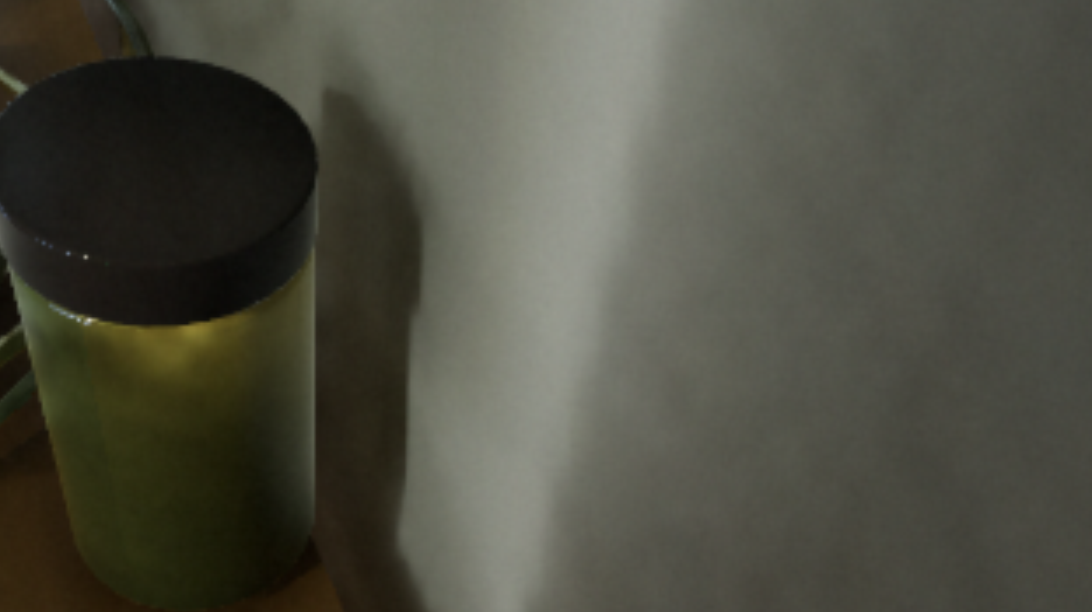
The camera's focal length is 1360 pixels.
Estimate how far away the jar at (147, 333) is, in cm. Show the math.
True size ≈ 4.1 cm
Edges: (24, 333), (315, 333)
Size in the image = 315 - 24 = 291 px
Depth = focal length * true size / size in the image = 1360 * 4.1 / 291 = 19.2 cm
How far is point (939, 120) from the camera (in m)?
0.097
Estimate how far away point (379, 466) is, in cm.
26.6
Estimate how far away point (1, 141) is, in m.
0.181
